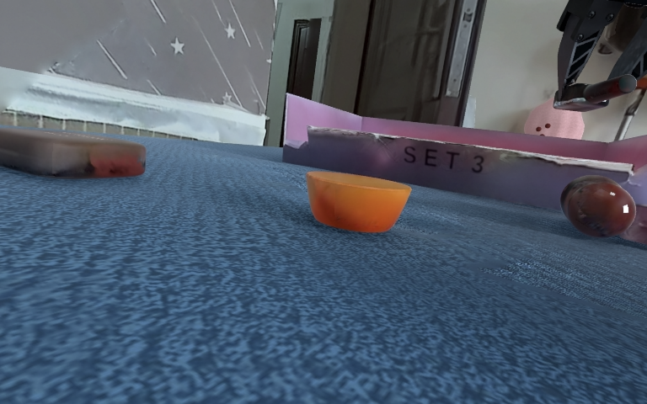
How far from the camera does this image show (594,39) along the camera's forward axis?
0.32 metres

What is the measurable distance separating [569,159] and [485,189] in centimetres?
6.2

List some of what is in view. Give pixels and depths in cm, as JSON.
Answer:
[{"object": "orange half-dome", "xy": [350, 200], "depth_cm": 12.5}, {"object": "brown eyeshadow compact", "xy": [82, 164], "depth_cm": 15.2}]

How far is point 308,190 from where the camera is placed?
0.452 ft

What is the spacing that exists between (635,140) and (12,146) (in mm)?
470

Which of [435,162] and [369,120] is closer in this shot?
[435,162]

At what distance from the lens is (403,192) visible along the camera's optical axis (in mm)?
129

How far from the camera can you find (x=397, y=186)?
136mm

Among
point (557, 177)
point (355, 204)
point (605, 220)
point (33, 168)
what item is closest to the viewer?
point (355, 204)

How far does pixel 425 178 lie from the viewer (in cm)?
33.0

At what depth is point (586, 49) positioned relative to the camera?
323 millimetres

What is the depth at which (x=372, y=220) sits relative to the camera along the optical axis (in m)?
0.13

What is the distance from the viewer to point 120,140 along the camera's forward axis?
0.17 metres

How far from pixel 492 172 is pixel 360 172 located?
0.376 feet

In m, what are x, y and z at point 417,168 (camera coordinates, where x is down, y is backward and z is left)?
(-0.029, -0.332, -0.083)

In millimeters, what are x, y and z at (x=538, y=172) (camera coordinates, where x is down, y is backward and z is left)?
(-22, -290, -166)

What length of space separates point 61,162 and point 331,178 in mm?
106

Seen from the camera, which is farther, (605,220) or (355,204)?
(605,220)
